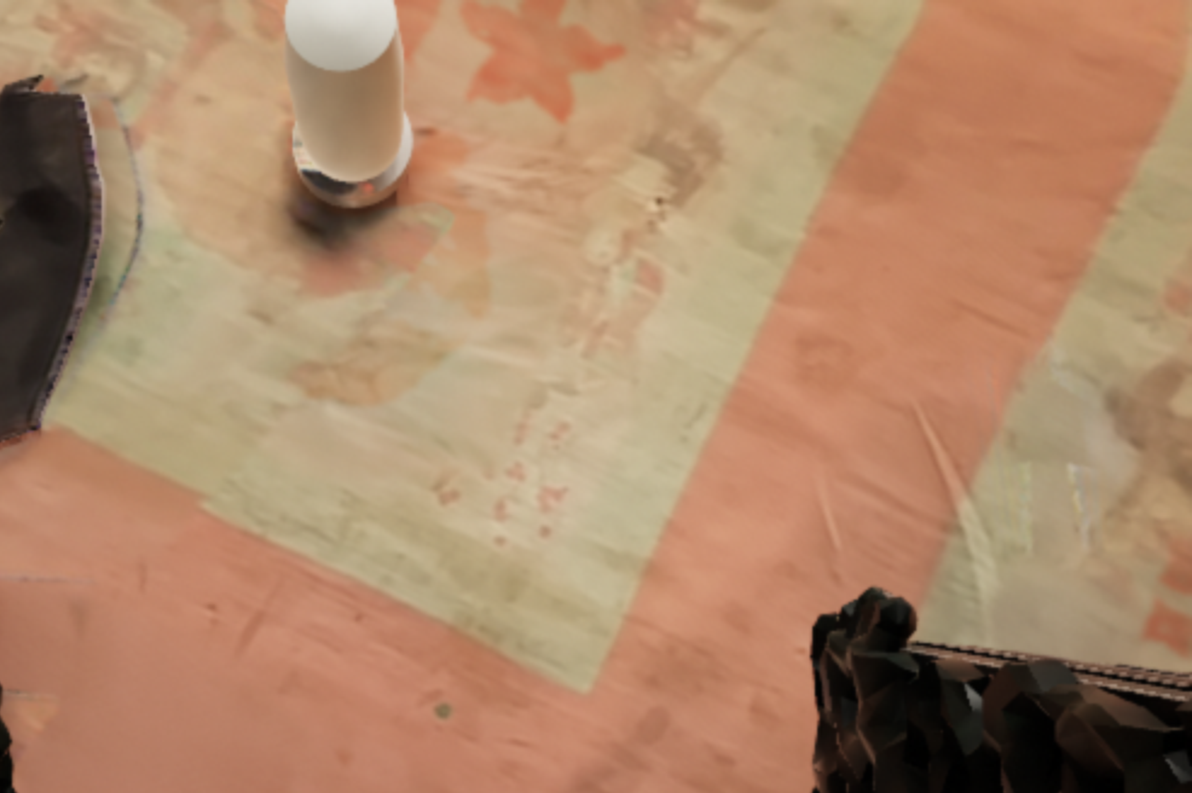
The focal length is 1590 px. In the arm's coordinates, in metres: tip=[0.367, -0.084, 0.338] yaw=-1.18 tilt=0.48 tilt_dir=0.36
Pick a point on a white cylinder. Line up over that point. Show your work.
White cylinder: at (354, 117)
Going straight down, the gripper lands at: (399, 719)
Gap right in the picture ~ -0.009 m
Gap up in the picture ~ 0.124 m
Picture right, in the arm's axes = (cos(yaw), sin(yaw)) = (cos(-1.18), sin(-1.18)) = (0.381, -0.925)
Picture up, in the arm's axes = (-sin(yaw), cos(yaw)) = (0.925, 0.381)
Move = gap right * picture right + gap up * picture up = -0.009 * (0.381, -0.925) + 0.124 * (0.925, 0.381) = (0.111, 0.056) m
Goal = tip + move = (0.367, -0.084) + (0.111, 0.056) = (0.478, -0.028) m
Distance to move = sqrt(0.111**2 + 0.056**2) = 0.124 m
Lined up already (within 0.02 m)? 0.124 >= 0.02, so no
